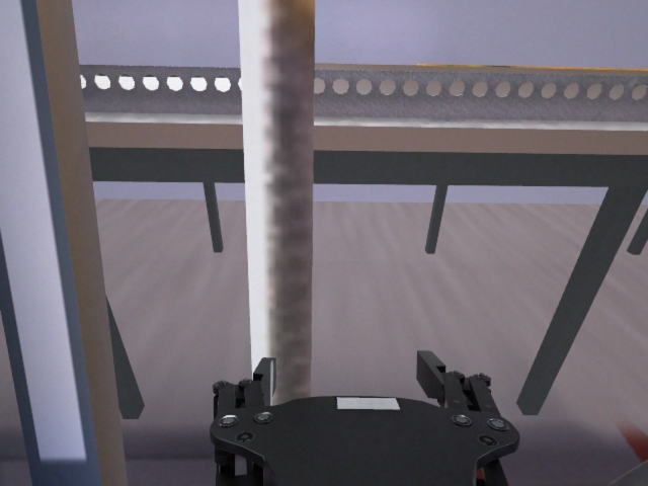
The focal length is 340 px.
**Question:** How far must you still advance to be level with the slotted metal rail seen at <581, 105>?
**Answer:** Close to 4.8 inches.

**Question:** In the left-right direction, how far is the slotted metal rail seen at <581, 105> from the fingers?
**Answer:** 8.2 inches right, roughly.

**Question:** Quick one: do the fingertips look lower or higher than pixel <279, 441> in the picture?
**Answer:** In the picture, the fingertips appear higher than pixel <279, 441>.

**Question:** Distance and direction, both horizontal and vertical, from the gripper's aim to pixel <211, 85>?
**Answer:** Move 4.1 inches left and 7.4 inches up.

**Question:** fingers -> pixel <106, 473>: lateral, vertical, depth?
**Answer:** To get to pixel <106, 473>: 7.2 inches left, 4.8 inches down and 3.6 inches forward.

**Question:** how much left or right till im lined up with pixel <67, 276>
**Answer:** About 7.3 inches left, I think.

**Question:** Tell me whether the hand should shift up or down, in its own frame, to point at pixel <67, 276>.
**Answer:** In gripper coordinates, pointing straight at pixel <67, 276> requires the gripper to move up.

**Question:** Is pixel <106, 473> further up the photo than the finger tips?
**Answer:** No.

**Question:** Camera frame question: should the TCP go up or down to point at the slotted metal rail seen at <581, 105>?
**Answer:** Head up to aim at the slotted metal rail seen at <581, 105>.

